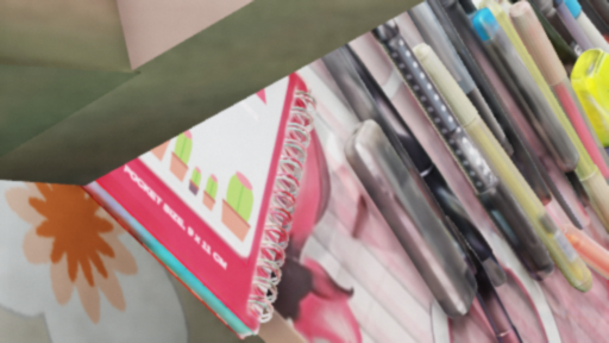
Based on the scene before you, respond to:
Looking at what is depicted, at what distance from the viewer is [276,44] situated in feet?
1.829

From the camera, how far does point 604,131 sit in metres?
0.999

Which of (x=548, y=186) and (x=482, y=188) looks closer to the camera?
(x=482, y=188)

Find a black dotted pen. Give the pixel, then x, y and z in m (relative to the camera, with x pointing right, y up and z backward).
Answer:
[458,148], at (0.062, 0.009, -0.911)

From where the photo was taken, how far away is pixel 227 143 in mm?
779

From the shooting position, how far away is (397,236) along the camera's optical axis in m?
0.861

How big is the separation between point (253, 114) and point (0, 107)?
25.8 cm

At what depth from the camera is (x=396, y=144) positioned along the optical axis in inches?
34.18

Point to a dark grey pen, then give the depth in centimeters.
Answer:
(332, 64), 85.4 centimeters

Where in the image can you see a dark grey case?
[374,153]

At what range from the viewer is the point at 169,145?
0.750m

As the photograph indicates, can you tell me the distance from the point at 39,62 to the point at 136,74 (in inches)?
1.22

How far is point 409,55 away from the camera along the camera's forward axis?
895mm

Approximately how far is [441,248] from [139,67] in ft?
1.118

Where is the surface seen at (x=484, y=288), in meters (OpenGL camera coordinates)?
(0.071, -0.046, -0.895)

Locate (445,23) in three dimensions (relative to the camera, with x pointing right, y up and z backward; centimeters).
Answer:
(5.8, 6.1, -93.2)

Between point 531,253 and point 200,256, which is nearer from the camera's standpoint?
point 200,256

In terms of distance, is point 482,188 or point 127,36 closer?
point 127,36

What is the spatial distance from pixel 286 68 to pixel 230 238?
194 mm

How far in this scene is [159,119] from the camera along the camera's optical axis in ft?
1.932
